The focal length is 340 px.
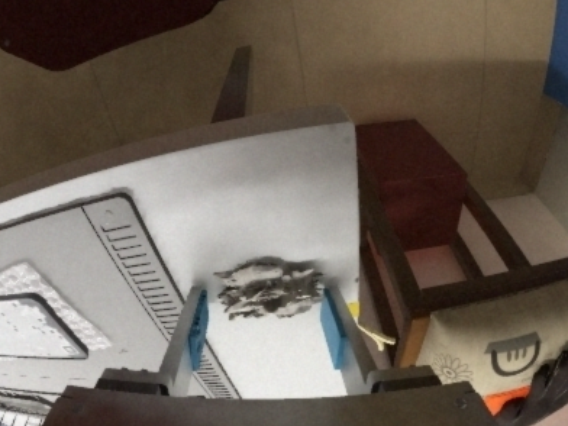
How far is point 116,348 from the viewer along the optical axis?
0.220 meters

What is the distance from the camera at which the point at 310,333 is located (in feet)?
0.718

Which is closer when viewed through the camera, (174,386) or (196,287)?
(174,386)

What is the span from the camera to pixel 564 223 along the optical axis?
2.840 feet

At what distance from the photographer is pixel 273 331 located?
0.704 ft

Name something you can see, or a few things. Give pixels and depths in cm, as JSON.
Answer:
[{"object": "seat", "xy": [538, 307], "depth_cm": 35.0}, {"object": "black glove", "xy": [515, 409], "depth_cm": 33.8}, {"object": "bubble wrap", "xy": [25, 283], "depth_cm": 17.0}]

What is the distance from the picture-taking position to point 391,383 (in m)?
0.105

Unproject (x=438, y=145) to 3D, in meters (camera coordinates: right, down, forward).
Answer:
(0.398, -0.180, 0.818)

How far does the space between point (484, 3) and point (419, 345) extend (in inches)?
37.00

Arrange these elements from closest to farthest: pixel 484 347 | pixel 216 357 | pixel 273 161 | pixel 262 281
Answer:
pixel 273 161, pixel 262 281, pixel 216 357, pixel 484 347

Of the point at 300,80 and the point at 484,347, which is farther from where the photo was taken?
the point at 300,80

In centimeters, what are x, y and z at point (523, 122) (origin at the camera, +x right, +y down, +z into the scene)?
(83.4, -33.5, 97.1)

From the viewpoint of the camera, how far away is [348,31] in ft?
2.668

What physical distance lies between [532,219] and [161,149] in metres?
1.170

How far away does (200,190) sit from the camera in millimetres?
148

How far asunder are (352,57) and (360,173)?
1.090 feet

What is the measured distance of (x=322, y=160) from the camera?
0.144 m

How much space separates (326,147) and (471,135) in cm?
108.0
